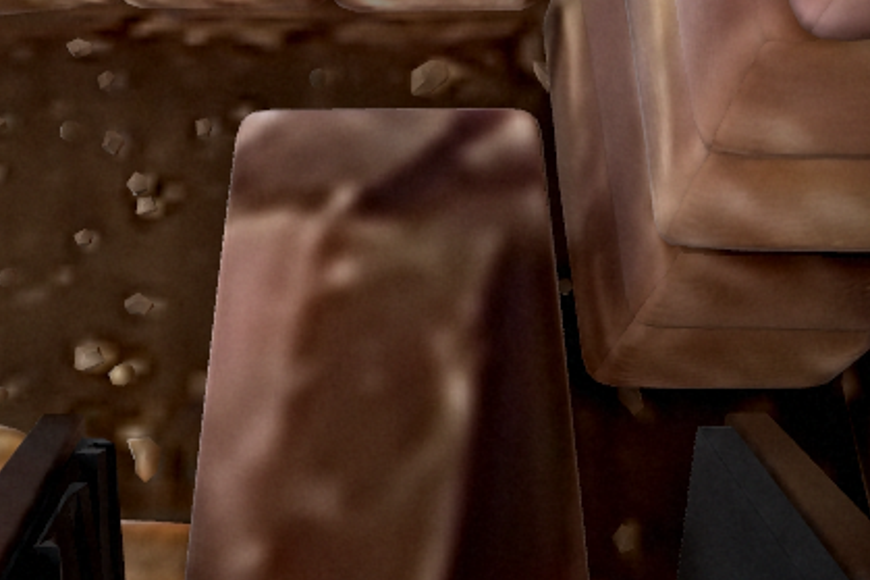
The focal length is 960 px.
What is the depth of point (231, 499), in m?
0.086
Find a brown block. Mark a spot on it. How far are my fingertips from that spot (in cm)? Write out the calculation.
Where the fingertips would meet: pixel (403, 511), depth ~ 9.2 cm
Brown block: pixel (389, 352), depth ~ 9.2 cm
Ahead = object depth - fingertip depth = 9.2 - 9.2 = 0.0 cm
Right of the fingertips ~ -0.1 cm
Down from the fingertips ~ -1.5 cm
Distance = sqrt(ahead**2 + right**2 + down**2) = sqrt(0.0**2 + (-0.1)**2 + (-1.5)**2) = 1.5 cm
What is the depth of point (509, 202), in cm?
9.7
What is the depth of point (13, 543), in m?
0.071
